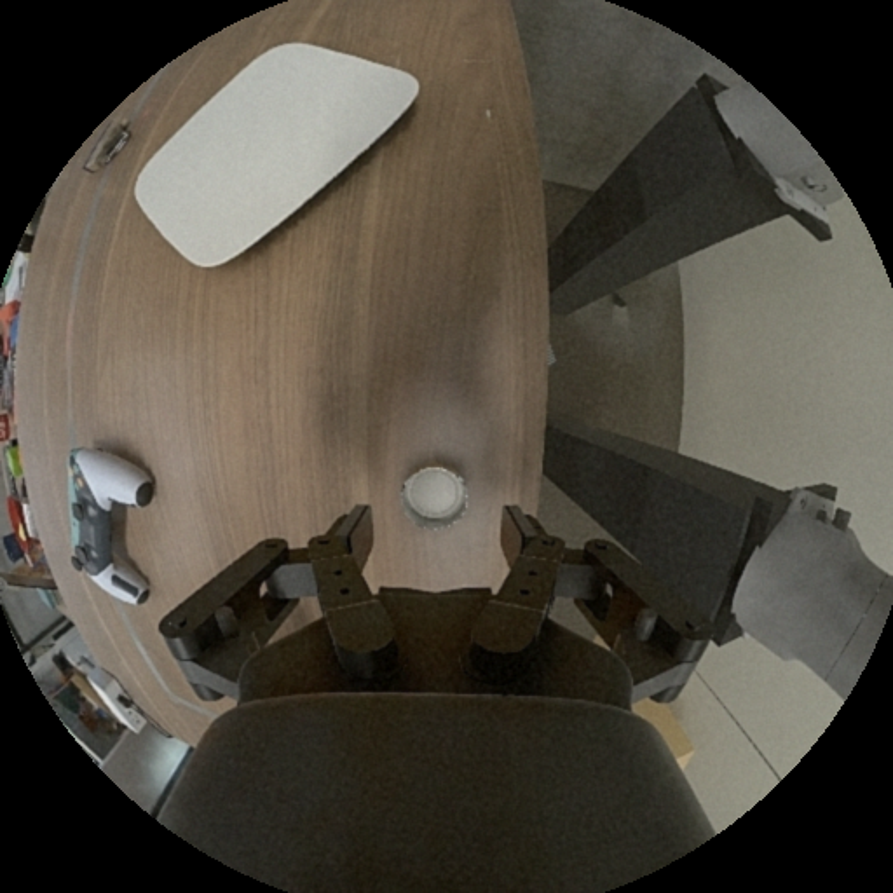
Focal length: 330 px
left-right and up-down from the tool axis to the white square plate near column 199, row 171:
19.6 cm to the left and 25.9 cm up
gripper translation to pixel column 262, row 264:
11.7 cm to the left, 15.3 cm up and 5.0 cm forward
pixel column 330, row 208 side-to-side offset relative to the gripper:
7.0 cm to the left
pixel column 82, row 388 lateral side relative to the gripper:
left
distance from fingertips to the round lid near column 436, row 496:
4.9 cm
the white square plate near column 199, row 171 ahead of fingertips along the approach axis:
4.3 cm
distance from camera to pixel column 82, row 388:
17.6 cm
